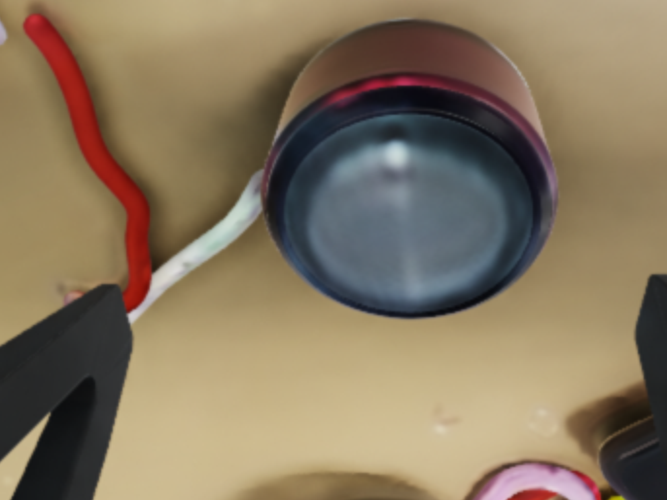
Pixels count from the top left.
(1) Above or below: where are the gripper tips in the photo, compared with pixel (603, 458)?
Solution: above
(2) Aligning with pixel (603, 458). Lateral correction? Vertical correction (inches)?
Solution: right by 3.0 and down by 4.8
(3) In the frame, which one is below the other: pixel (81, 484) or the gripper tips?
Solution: pixel (81, 484)
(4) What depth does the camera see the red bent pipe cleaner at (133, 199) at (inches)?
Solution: 7.7
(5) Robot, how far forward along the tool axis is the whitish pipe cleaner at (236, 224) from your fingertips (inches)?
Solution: 2.7
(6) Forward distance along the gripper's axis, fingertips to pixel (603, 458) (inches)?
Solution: 2.3
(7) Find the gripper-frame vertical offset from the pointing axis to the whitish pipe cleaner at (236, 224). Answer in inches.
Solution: down by 1.4
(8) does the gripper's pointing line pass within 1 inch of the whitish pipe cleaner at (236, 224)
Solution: no
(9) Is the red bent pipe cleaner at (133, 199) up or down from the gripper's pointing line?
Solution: down
